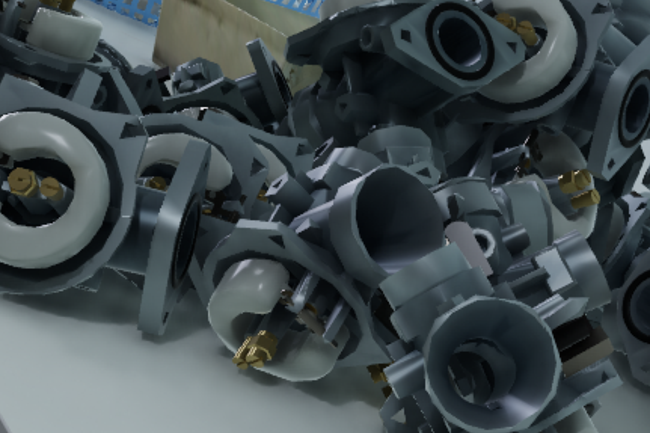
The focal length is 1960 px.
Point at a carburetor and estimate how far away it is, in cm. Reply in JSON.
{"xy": [429, 49], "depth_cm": 66.5}
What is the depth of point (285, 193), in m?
0.569
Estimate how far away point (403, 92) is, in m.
0.686
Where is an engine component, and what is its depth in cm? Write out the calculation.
Position in the image: (41, 225)
Endpoints: (16, 293), (84, 107)
Size in pixels = sqrt((84 - 16)^2 + (293 - 107)^2) = 198 px
Actual size ≈ 5.5 cm
Distance from the camera = focal length * actual size / size in pixels = 1960 * 5.5 / 198 = 54.4 cm
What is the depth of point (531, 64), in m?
0.695
